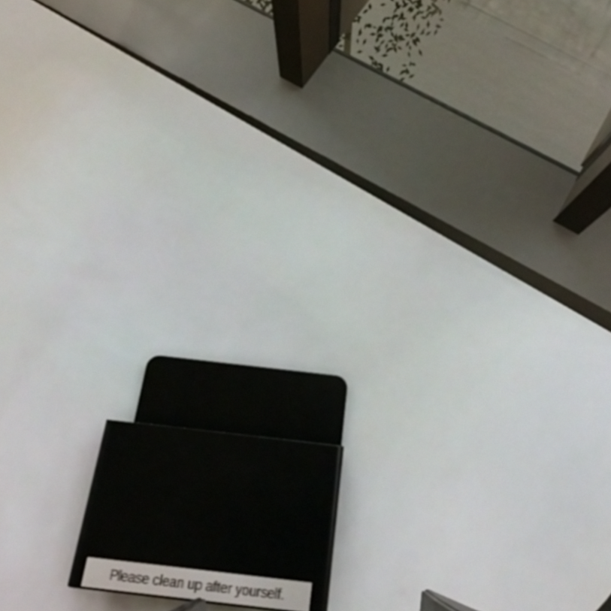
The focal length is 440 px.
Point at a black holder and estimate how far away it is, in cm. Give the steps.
Pixel: (182, 529)
Opposite edges: (94, 468), (338, 496)
Apparent size = √((338 − 94)² + (496 − 468)²) = 246 px
Physical size ≈ 12.2 cm
Depth = focal length × physical size ÷ apparent size = 440 × 12.2 ÷ 246 = 21.8 cm
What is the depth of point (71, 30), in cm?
33.2
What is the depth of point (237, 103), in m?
1.088
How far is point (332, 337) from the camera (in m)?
0.278
